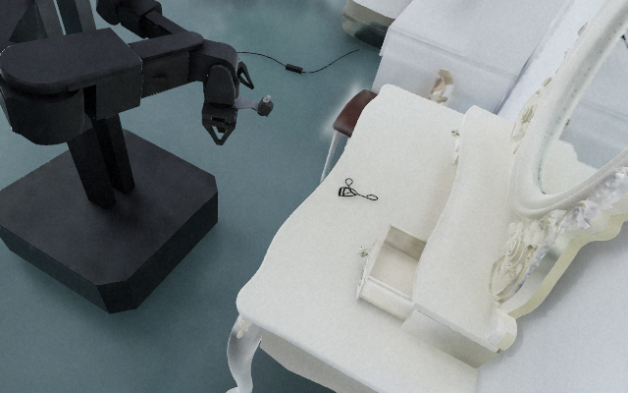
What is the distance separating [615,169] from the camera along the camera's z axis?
1.553 ft

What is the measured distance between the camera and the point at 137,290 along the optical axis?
130.3 centimetres

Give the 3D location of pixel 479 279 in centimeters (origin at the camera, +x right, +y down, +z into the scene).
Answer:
(31.8, 16.0, 72.1)

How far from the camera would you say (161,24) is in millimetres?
1118

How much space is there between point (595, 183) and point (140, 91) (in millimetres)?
680

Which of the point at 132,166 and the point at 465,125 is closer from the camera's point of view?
the point at 465,125

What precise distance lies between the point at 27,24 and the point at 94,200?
916 millimetres

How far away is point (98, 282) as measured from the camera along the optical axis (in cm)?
118.4

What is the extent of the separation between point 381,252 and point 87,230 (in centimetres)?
104.0

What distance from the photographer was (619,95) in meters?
0.62

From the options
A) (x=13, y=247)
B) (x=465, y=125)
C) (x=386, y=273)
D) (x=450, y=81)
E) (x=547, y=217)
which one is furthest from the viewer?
(x=450, y=81)

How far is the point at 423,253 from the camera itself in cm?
73.2

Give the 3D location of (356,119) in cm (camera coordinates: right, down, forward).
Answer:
(20.0, -36.2, 175.9)

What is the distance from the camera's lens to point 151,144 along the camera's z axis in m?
1.62

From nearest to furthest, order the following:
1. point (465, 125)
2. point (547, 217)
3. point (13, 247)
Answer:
point (547, 217), point (465, 125), point (13, 247)

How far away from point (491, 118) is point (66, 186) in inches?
58.85

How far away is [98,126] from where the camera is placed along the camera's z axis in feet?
3.98

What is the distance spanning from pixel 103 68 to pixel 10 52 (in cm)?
10.2

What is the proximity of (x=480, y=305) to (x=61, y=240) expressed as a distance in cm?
128.4

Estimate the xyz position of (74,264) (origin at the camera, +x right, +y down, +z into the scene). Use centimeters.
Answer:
(-77.3, 22.0, 120.6)

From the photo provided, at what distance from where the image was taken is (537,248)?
57.8cm

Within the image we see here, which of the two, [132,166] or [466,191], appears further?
[132,166]

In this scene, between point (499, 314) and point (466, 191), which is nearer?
point (499, 314)
